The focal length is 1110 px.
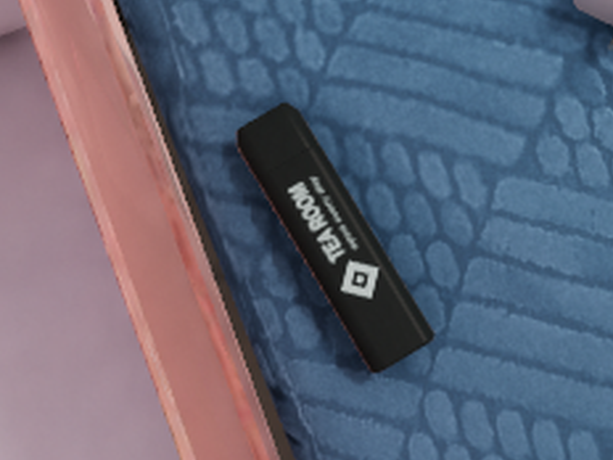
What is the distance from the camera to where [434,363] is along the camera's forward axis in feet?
1.055

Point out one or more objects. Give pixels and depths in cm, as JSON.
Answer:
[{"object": "black rectangular bar", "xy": [387, 326], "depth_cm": 30.8}]

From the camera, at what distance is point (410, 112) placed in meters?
0.324

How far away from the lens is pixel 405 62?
32.7cm

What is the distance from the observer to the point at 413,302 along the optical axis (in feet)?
1.018

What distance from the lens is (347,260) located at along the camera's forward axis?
1.017ft

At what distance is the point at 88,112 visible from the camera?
224 mm
